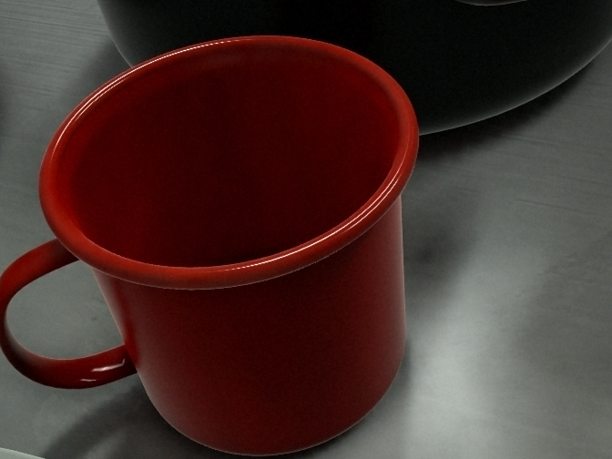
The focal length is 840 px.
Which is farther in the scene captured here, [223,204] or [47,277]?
[47,277]

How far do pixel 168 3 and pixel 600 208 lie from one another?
0.526 feet

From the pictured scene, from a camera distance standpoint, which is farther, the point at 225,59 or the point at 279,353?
the point at 225,59

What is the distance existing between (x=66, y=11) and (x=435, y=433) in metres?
0.299

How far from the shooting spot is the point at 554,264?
26.7 cm

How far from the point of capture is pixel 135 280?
17.2 cm

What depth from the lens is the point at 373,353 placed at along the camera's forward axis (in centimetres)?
21.6

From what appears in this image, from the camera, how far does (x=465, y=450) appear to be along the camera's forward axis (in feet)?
0.736

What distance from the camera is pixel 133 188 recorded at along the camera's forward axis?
23.9 cm

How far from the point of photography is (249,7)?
0.267m

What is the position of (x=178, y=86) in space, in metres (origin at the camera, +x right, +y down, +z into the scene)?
(-0.035, -0.039, 0.233)

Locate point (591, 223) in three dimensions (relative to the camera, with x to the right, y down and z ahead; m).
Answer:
(0.094, -0.002, 0.278)

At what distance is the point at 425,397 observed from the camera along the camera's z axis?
0.238 m

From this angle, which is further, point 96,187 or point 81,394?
point 81,394

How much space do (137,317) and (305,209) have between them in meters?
0.087

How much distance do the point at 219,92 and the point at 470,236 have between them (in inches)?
3.89

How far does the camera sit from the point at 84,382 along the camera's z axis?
0.768 feet
